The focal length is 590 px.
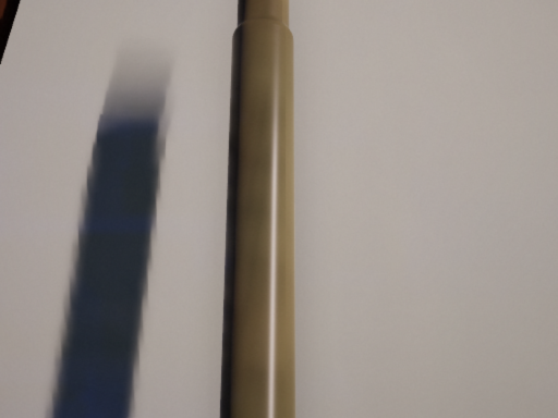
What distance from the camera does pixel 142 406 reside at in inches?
4.52

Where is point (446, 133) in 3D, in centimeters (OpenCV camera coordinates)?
(3.6, -1.7, 12.9)

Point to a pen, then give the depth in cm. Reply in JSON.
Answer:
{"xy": [253, 188], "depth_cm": 8.8}

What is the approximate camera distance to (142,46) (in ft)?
0.440

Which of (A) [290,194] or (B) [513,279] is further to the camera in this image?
(B) [513,279]

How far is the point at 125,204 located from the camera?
0.410ft

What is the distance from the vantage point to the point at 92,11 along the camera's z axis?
0.136 m

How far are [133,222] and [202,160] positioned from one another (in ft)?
0.064

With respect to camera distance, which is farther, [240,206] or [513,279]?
[513,279]

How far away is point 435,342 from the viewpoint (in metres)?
0.118

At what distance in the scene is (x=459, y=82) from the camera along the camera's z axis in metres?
0.133

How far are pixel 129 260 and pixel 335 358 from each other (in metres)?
0.046

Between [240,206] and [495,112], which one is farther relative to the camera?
[495,112]

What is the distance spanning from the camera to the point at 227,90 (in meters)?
0.132

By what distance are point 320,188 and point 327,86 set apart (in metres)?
0.024

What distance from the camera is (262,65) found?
9.4cm

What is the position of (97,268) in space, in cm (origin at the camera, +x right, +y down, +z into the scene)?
(-3.7, 1.2, 12.2)

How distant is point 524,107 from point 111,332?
10.0cm
